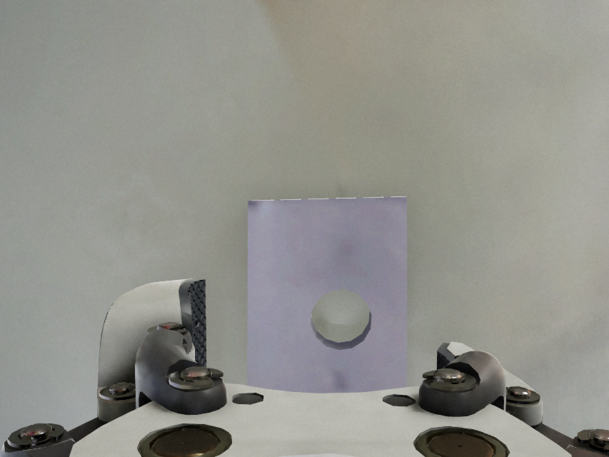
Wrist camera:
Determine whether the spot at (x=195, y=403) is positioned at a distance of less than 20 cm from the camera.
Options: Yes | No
Yes
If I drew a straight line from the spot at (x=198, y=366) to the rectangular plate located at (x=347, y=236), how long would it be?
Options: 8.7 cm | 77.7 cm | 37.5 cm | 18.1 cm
8.7 cm
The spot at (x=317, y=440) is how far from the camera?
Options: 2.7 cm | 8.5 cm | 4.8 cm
8.5 cm
